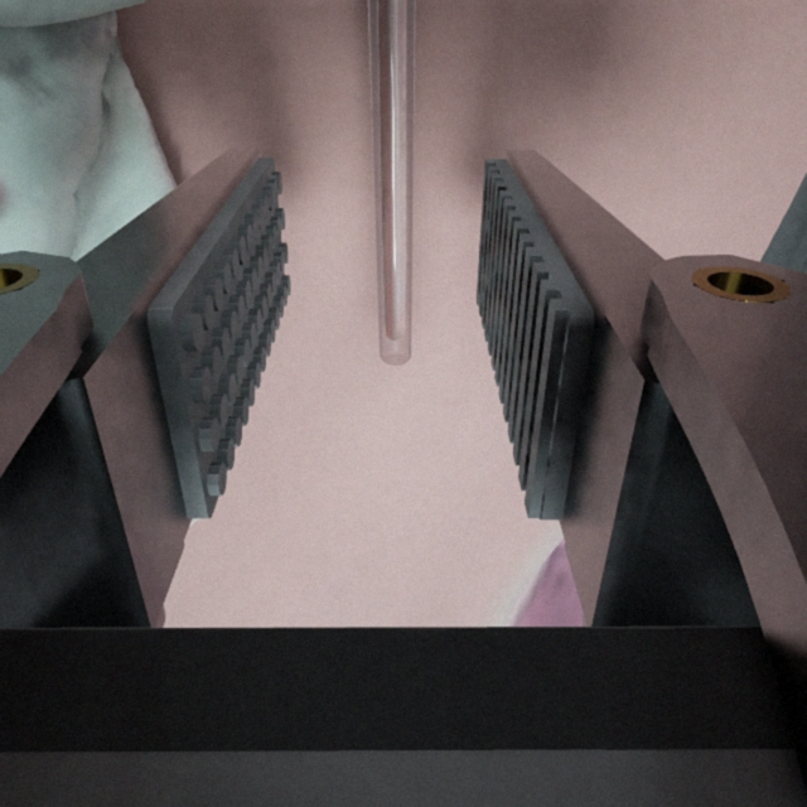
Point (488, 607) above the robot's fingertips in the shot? no
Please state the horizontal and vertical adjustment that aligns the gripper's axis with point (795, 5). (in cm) 7.0 centimeters right, then 2.8 centimeters up
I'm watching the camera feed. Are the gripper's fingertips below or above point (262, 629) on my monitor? above
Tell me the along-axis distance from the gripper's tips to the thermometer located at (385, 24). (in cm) 2.7 centimeters
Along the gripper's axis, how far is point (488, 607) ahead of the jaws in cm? 3.2 centimeters
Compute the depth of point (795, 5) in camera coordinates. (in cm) 11.9 centimeters
